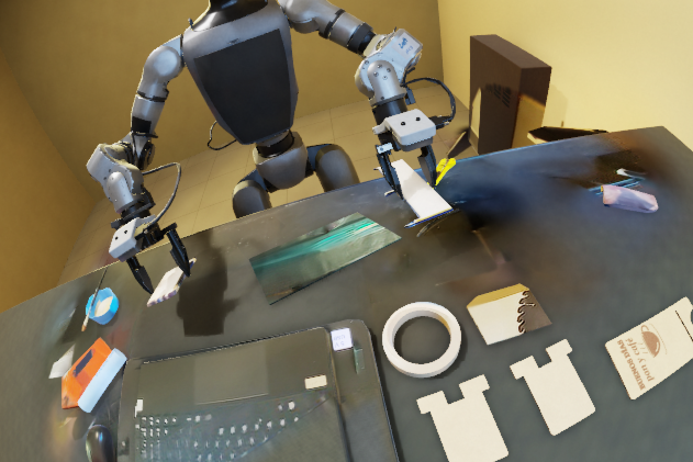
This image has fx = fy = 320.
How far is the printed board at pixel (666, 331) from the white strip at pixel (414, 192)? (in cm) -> About 43.6 centimeters
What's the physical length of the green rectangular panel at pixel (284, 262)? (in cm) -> About 21.7 centimeters
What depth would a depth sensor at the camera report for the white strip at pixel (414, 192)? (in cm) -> About 47.8 centimeters
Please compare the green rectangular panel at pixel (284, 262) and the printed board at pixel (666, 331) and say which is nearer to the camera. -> The printed board
